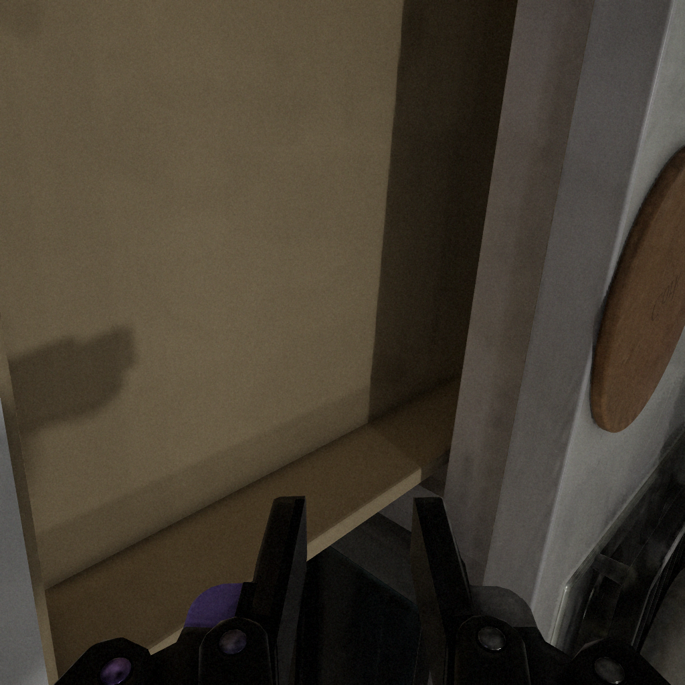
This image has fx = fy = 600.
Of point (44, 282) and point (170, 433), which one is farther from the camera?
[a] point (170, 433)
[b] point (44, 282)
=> [a] point (170, 433)
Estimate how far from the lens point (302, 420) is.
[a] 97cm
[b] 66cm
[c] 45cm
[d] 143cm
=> [c] 45cm
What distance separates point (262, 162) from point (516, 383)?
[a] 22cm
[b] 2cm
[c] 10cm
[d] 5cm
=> [a] 22cm
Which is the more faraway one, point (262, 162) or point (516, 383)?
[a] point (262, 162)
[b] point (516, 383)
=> [b] point (516, 383)
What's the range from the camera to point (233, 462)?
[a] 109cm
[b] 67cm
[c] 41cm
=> [c] 41cm
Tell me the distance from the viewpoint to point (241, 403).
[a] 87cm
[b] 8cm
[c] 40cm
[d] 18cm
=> [c] 40cm
